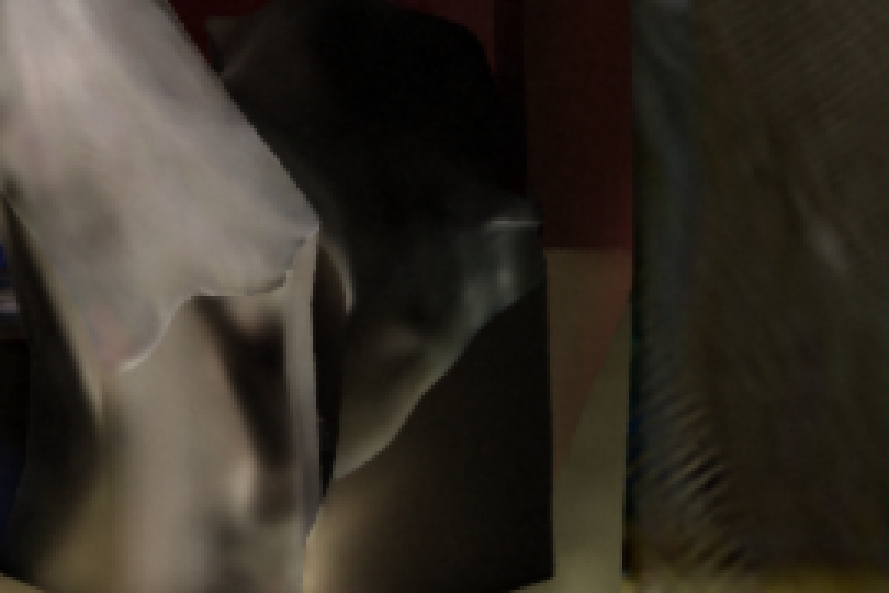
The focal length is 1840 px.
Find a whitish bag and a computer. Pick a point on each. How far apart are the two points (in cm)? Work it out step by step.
Whitish bag: at (172, 443), depth ≈ 88.4 cm
Computer: at (775, 136), depth ≈ 80.8 cm
Difference across the image ≈ 31.8 cm
Depth difference = 88.4 - 80.8 = 7.6 cm
Straight-line distance = sqrt(difference across the image^2 + depth difference^2) = sqrt(31.8^2 + 7.6^2) = 32.7 cm
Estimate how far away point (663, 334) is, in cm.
83.7
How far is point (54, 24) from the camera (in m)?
0.86
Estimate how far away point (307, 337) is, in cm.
90.1
